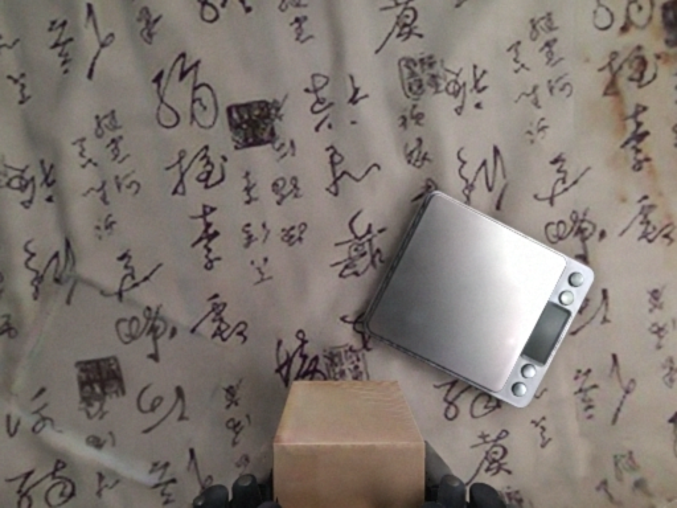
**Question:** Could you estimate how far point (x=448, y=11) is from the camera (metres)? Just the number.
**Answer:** 0.226

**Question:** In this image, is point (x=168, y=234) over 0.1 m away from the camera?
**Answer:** yes

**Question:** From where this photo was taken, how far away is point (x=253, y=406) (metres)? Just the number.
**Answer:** 0.238

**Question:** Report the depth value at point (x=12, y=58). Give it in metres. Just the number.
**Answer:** 0.227

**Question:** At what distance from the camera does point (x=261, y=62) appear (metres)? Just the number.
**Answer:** 0.227

